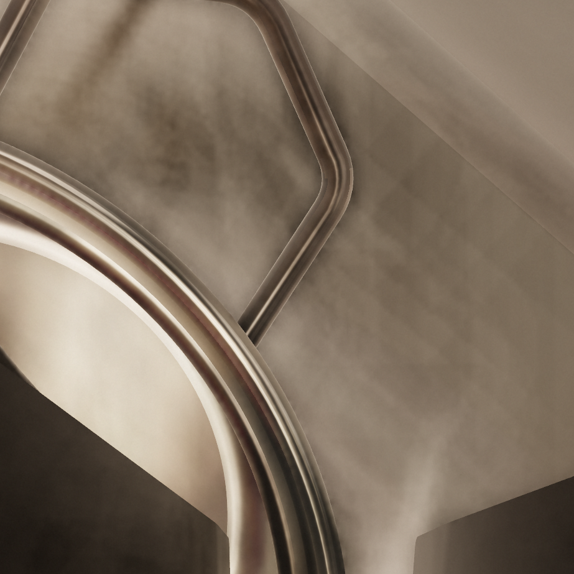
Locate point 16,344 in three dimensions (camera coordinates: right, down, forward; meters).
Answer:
(-0.034, 0.007, 0.096)

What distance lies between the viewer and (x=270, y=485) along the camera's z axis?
0.072 metres

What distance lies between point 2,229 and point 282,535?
52 mm

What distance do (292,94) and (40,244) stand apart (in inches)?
1.66

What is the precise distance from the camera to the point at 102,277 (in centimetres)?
9.5

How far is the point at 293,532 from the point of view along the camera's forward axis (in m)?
0.072

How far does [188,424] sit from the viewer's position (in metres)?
0.098

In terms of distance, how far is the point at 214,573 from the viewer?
0.070 m

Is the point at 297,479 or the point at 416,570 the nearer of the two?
the point at 297,479

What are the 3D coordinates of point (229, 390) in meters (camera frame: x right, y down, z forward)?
(-0.005, 0.010, 0.070)

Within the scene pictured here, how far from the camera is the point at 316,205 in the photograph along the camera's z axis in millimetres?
71

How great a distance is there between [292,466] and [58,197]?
31 millimetres

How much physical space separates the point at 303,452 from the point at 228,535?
0.038m

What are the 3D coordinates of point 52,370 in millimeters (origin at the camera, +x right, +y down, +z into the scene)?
(-30, 11, 97)

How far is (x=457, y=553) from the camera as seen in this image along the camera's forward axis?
69 millimetres

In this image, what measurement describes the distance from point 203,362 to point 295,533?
0.019 metres

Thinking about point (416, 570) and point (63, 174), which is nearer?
point (63, 174)

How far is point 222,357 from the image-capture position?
0.070 meters

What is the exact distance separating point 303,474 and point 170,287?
0.066 feet

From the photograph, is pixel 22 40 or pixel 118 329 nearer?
pixel 22 40

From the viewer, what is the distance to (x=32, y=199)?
0.223ft
